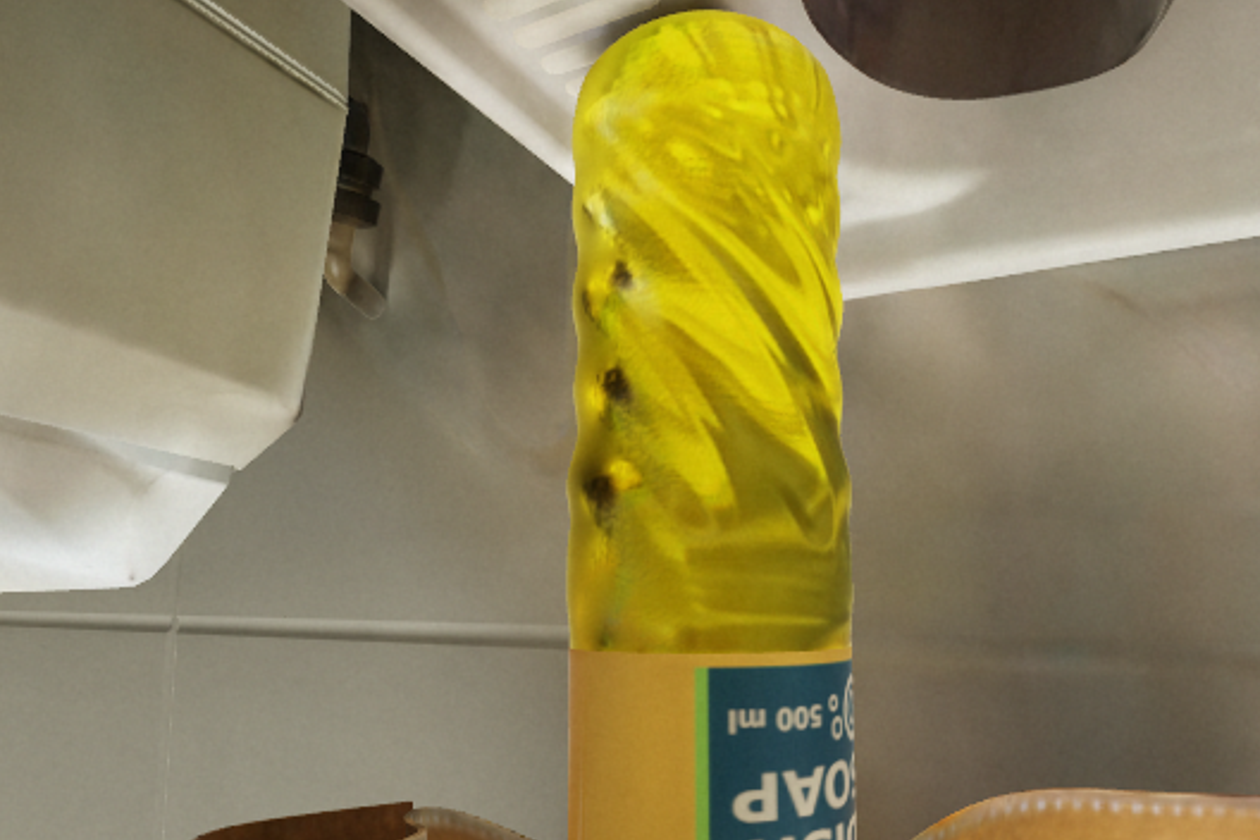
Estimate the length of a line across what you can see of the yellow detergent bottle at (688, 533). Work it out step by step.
Actual span ≈ 5.9 cm
Edges: (568, 534), (849, 532)
Apparent span = √((849 - 568)² + (534 - 532)²) = 281 px
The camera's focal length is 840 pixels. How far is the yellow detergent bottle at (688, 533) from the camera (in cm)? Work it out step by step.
Depth = focal length · actual span / apparent span = 840 · 5.9 / 281 = 17.6 cm
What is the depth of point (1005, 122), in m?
0.263
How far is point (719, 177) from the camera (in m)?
0.167
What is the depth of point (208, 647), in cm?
43.8
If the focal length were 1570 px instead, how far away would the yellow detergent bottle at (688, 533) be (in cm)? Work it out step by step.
Depth = focal length · actual span / apparent span = 1570 · 5.9 / 281 = 33.0 cm
